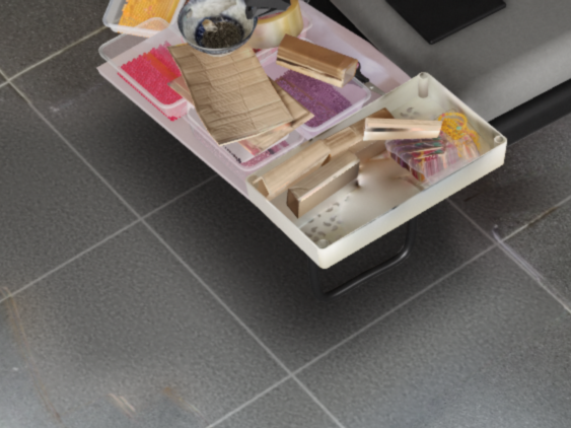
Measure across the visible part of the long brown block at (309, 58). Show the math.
Actual size ~ 12.5 cm
Opposite edges: (277, 47), (354, 75)
Size in pixels = sqrt((354 - 277)**2 + (75 - 47)**2) = 82 px
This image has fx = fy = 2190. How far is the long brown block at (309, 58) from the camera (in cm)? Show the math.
Distance = focal length * actual size / size in pixels = 2190 * 12.5 / 82 = 333.8 cm
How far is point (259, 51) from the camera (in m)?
3.42
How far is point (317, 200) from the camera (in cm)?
322.3
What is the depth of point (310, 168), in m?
3.24
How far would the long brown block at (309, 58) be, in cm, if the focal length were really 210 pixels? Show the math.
Distance = focal length * actual size / size in pixels = 210 * 12.5 / 82 = 32.0 cm
